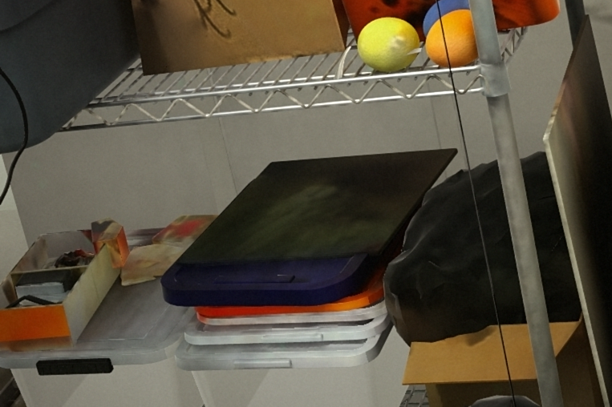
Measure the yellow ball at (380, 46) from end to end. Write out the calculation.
Actual size ~ 7.2 cm
Endpoints: (359, 54), (417, 34)
Apparent size = sqrt((417 - 359)**2 + (54 - 34)**2) = 61 px
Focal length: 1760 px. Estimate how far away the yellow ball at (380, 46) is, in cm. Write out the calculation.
Depth = focal length * actual size / apparent size = 1760 * 7.2 / 61 = 207.7 cm
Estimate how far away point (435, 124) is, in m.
3.243
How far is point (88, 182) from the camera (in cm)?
345.4
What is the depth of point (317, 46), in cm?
212.0
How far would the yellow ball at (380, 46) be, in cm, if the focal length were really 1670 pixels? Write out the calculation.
Depth = focal length * actual size / apparent size = 1670 * 7.2 / 61 = 197.1 cm
